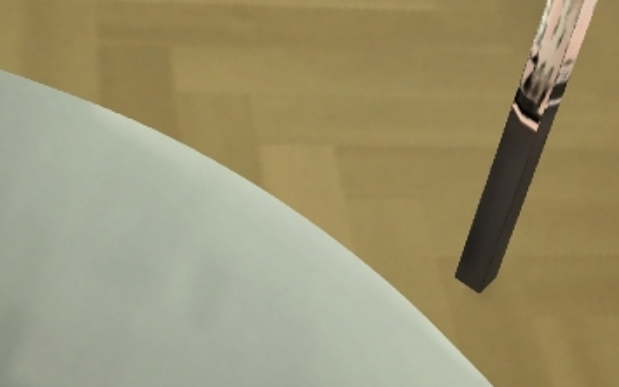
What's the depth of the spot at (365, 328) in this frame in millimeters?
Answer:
Approximately 623 millimeters.
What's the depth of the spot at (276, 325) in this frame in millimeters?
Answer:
Approximately 647 millimeters.
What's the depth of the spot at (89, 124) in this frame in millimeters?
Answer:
Approximately 671 millimeters.
